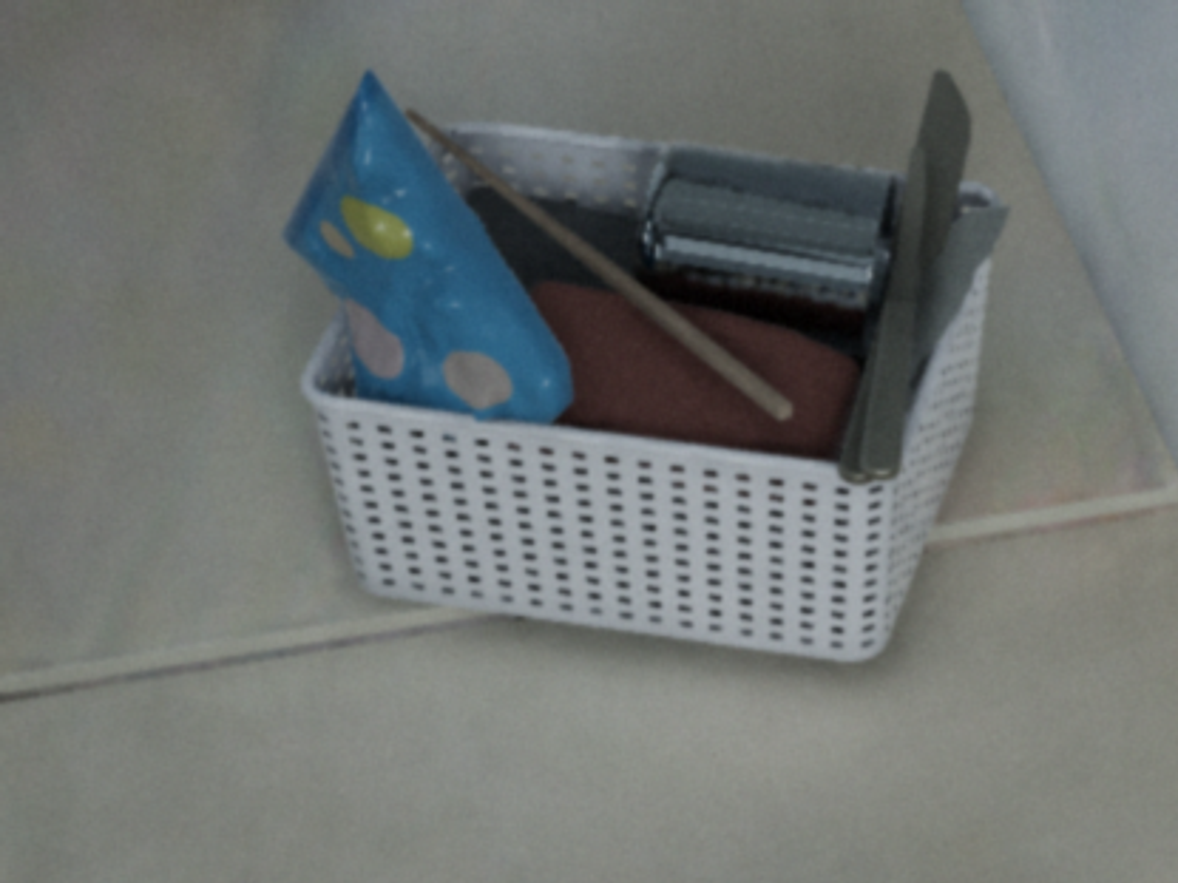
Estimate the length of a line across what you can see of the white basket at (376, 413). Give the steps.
Actual size ≈ 21.4 cm
Edges: (337, 501), (956, 457)
Size in the image = sqrt((956 - 337)^2 + (501 - 457)^2) = 621 px
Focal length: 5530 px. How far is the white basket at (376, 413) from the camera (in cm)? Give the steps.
Depth = focal length * actual size / size in the image = 5530 * 21.4 / 621 = 190.6 cm
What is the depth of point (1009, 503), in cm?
194.1
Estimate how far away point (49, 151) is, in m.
2.127
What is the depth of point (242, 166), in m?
2.117
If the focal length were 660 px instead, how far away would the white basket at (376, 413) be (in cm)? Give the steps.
Depth = focal length * actual size / size in the image = 660 * 21.4 / 621 = 22.7 cm
